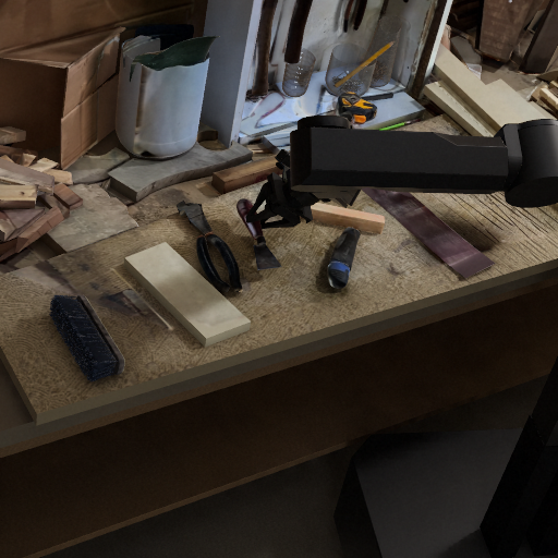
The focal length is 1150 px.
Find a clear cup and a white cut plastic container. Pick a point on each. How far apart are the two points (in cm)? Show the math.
Clear cup: at (341, 70), depth ≈ 255.6 cm
White cut plastic container: at (142, 126), depth ≈ 225.5 cm
Gap across the image ≈ 43.8 cm
Depth gap = 255.6 - 225.5 = 30.1 cm
Distance = √(gap across the image² + depth gap²) = √(43.8² + 30.1²) = 53.1 cm
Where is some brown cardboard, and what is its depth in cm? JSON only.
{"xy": [94, 117], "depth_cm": 227.6}
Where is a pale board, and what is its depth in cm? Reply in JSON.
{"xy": [201, 301], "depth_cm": 199.4}
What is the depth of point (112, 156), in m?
2.30
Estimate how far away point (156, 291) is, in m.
2.00
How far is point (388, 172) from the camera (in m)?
1.74
